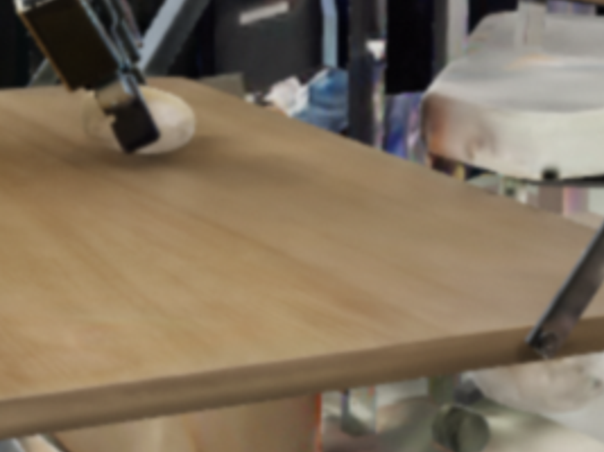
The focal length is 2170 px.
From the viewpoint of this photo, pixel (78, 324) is 84 cm away.
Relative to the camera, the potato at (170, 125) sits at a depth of 114 cm.
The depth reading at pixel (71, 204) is 105 cm.
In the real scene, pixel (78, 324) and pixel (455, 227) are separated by 22 cm, point to point.
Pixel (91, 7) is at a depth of 112 cm.
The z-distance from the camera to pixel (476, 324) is 83 cm.
